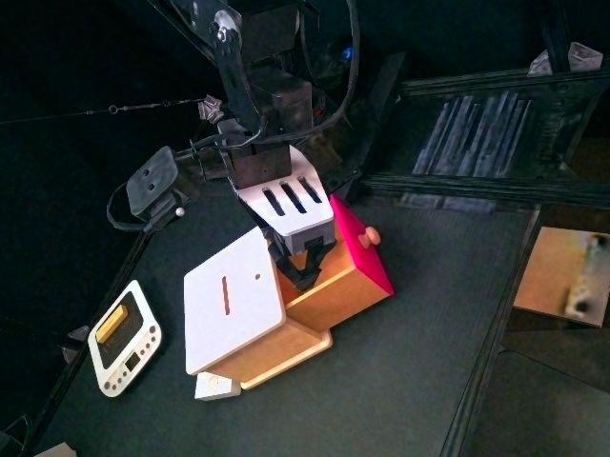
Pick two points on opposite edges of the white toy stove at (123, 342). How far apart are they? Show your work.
Physical size: about 15.8 cm
Endpoints: (96, 376), (152, 306)
Apparent size = sqrt((152 - 96)^2 + (376 - 306)^2) = 90 px
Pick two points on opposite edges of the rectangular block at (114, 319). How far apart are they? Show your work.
Physical size: about 7.8 cm
Endpoints: (97, 340), (125, 307)
Apparent size = sqrt((125 - 97)^2 + (340 - 307)^2) = 43 px
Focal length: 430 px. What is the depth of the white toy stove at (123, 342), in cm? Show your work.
Depth = focal length * physical size / apparent size = 430 * 15.8 / 90 = 75.5 cm
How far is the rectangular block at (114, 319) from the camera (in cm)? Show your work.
Depth = focal length * physical size / apparent size = 430 * 7.8 / 43 = 78.0 cm
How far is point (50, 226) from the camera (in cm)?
82.0
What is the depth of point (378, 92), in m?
0.666
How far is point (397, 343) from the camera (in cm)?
49.5
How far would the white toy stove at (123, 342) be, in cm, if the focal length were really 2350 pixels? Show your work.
Depth = focal length * physical size / apparent size = 2350 * 15.8 / 90 = 412.6 cm
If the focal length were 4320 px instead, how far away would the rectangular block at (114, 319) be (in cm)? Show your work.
Depth = focal length * physical size / apparent size = 4320 * 7.8 / 43 = 783.6 cm
